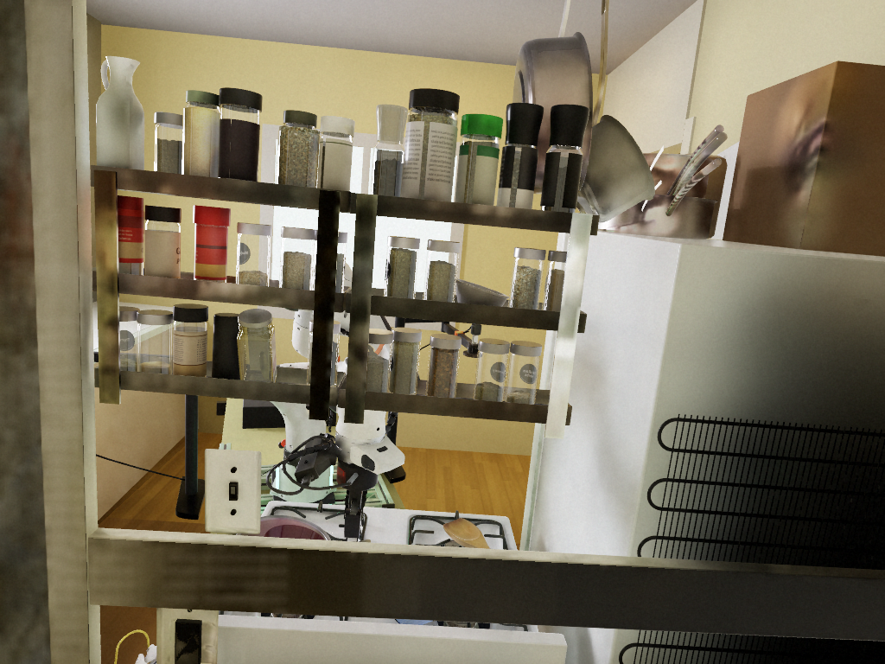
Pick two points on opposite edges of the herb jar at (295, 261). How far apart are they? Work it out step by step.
Actual size ≈ 7.6 cm
Edges: (295, 288), (297, 227)
Size in pixels = √((297 - 295)² + (288 - 227)²) = 61 px
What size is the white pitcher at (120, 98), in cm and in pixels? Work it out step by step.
Actual size ≈ 12.6 cm
Edges: (120, 57), (120, 167)
Size in pixels = 167 - 57 = 110 px
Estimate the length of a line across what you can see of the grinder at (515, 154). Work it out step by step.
Actual size ≈ 4.5 cm
Edges: (502, 153), (537, 157)
Size in pixels = √((537 - 502)² + (157 - 153)²) = 35 px
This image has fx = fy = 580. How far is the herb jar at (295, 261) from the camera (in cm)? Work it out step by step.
Depth = focal length · actual size / size in pixels = 580 · 7.6 / 61 = 72.3 cm
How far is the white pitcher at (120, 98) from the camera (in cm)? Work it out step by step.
Depth = focal length · actual size / size in pixels = 580 · 12.6 / 110 = 66.4 cm
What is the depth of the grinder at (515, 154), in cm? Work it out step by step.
Depth = focal length · actual size / size in pixels = 580 · 4.5 / 35 = 74.6 cm
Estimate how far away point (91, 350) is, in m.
0.738
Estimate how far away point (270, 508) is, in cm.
140.2
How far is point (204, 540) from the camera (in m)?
0.777
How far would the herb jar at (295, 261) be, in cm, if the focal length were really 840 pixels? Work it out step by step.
Depth = focal length · actual size / size in pixels = 840 · 7.6 / 61 = 104.7 cm
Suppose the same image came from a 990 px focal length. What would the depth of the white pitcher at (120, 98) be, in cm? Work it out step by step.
Depth = focal length · actual size / size in pixels = 990 · 12.6 / 110 = 113.4 cm
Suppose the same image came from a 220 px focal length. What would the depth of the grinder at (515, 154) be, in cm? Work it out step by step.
Depth = focal length · actual size / size in pixels = 220 · 4.5 / 35 = 28.3 cm
